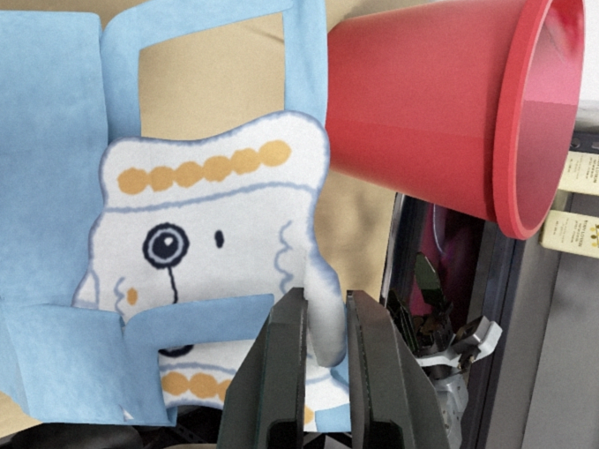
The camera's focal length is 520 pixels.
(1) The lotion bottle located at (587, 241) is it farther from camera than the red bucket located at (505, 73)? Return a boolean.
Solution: true
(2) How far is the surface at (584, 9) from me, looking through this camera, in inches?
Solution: 25.9 in
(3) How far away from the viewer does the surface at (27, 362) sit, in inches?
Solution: 8.1 in
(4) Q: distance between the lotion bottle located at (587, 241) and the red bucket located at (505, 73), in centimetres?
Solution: 49.4 cm
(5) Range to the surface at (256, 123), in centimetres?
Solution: 18.0 cm
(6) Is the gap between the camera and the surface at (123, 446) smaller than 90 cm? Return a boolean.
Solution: true
